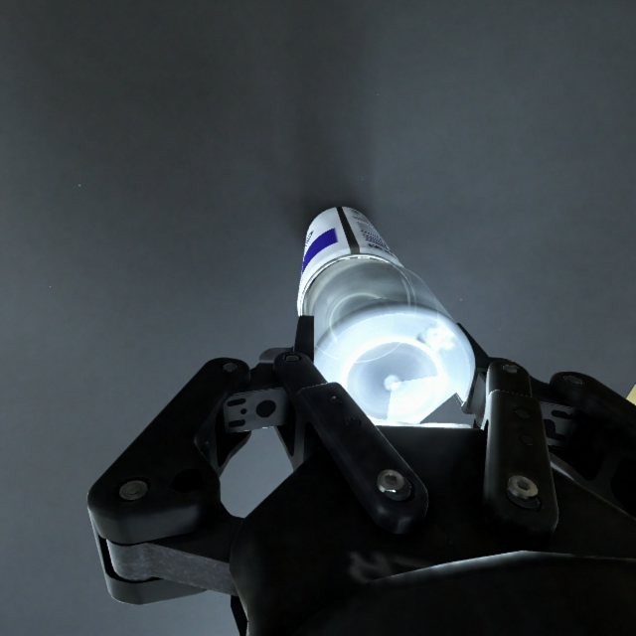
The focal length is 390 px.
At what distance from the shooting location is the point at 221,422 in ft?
0.385

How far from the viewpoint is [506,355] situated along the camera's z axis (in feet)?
1.278

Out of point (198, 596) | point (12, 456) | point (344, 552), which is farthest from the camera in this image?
point (198, 596)

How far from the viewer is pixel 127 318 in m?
0.374

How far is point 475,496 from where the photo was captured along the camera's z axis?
7.9 cm

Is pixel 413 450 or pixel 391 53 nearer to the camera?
pixel 413 450

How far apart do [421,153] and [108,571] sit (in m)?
0.328

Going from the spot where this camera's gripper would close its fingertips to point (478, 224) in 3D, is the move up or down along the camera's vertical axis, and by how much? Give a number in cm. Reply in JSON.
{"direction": "up", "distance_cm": 8.9}

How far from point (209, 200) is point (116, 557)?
0.989 ft

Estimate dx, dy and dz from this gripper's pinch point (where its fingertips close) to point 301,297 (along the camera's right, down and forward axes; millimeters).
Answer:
(-34, -17, 15)

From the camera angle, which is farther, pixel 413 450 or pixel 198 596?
pixel 198 596

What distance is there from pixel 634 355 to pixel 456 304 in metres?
0.194

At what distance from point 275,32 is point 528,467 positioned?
1.066ft

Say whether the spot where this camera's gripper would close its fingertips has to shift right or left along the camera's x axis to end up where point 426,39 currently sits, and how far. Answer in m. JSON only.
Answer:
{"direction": "right", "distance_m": 0.055}

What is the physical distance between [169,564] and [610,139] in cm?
40.4

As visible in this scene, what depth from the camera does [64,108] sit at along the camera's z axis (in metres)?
0.304

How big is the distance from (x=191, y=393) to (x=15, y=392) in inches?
16.51

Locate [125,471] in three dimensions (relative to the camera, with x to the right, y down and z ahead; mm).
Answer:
(-38, 30, 77)

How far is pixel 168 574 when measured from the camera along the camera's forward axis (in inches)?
2.95

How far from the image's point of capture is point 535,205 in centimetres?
33.3

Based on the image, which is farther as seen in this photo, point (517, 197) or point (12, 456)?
point (12, 456)

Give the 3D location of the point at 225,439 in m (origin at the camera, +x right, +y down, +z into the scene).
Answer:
(-0.029, 0.038, 0.120)

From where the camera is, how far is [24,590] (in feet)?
1.744

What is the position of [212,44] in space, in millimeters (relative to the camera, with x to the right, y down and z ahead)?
(-79, -203, 288)

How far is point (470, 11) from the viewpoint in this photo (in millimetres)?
280

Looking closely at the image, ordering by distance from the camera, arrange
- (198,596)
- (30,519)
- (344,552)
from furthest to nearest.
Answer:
(198,596)
(30,519)
(344,552)

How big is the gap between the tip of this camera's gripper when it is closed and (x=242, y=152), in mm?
220
